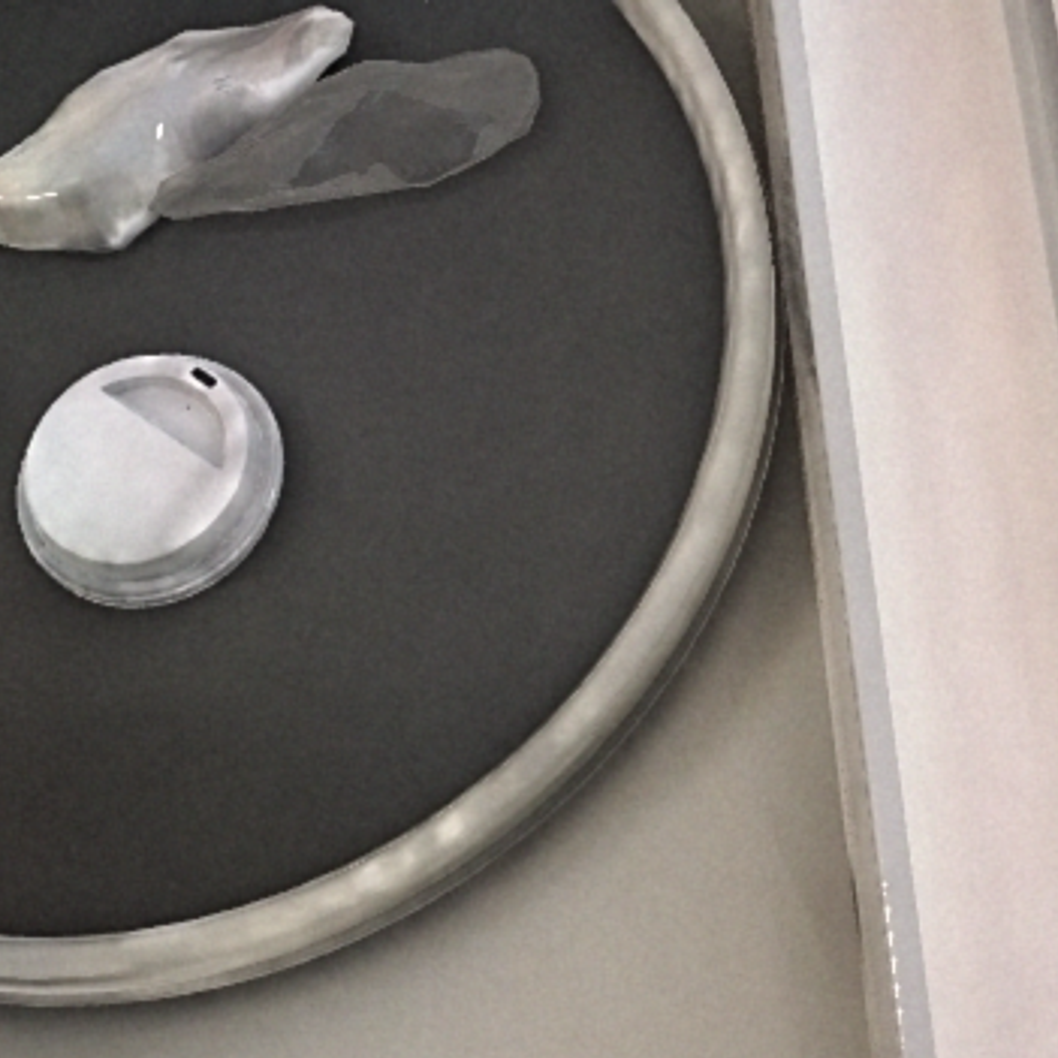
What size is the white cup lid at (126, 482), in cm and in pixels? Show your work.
True size ≈ 8.5 cm
Opposite edges: (18, 482), (279, 482)
Apparent size = 279 - 18 = 261 px
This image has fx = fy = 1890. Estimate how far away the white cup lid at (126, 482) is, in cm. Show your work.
Depth = focal length * true size / apparent size = 1890 * 8.5 / 261 = 61.6 cm
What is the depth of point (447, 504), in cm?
61.1
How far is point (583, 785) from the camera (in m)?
0.597
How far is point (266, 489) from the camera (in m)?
0.615
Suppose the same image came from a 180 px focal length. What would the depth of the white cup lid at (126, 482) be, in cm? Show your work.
Depth = focal length * true size / apparent size = 180 * 8.5 / 261 = 5.9 cm
